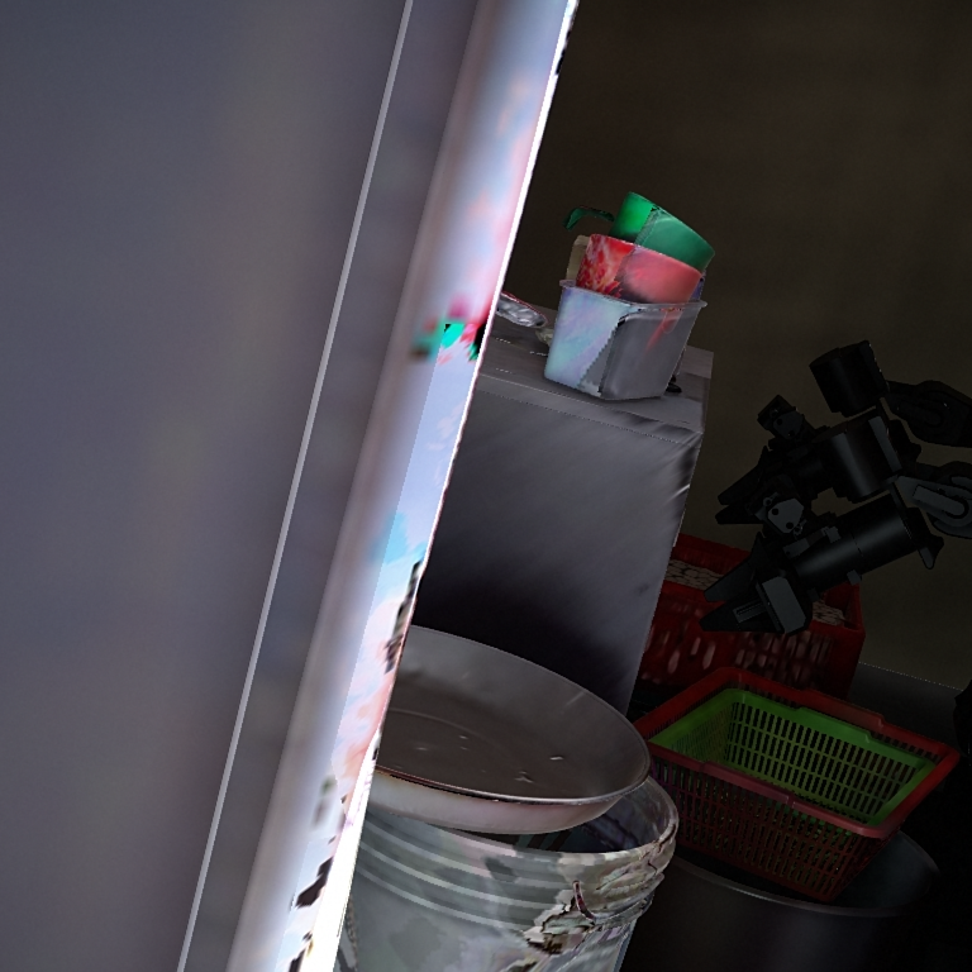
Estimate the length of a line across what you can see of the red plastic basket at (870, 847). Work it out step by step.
Real span ≈ 27.2 cm
Edge pixels: (635, 721), (900, 827)
Span in the image = √((900 - 635)² + (827 - 721)²) = 285 px
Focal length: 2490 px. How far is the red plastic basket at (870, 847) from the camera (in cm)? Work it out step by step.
Distance = focal length · real span / span in the image = 2490 · 27.2 / 285 = 237.6 cm
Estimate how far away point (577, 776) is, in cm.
212.0
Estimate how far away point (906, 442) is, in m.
2.655
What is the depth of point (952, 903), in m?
2.707
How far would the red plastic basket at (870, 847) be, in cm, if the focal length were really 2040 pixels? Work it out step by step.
Distance = focal length · real span / span in the image = 2040 · 27.2 / 285 = 194.7 cm
